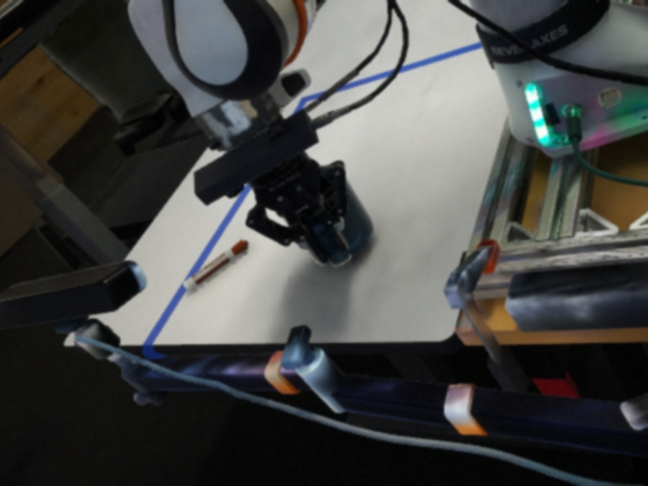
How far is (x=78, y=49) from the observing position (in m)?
2.23

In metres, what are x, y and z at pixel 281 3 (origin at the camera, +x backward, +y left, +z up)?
(-0.536, 0.036, 0.206)

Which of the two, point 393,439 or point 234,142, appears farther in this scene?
point 234,142

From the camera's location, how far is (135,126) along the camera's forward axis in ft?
7.28

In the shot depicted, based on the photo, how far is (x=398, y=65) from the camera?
1.996 feet

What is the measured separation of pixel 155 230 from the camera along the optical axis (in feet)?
4.06

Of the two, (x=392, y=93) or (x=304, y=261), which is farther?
(x=392, y=93)

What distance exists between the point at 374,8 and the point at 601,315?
1.14 m

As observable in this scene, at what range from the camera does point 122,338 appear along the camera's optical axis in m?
1.00

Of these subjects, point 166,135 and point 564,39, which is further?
point 166,135

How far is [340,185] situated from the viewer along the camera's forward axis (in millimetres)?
706

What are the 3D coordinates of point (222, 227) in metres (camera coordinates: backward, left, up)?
(-1.091, 0.177, 0.027)

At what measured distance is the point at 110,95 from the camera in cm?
221.4

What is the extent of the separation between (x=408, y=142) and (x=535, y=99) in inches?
12.37

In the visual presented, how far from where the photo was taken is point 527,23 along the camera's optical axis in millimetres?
620

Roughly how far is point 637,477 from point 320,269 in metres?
0.67

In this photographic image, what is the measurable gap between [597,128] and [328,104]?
0.65 m
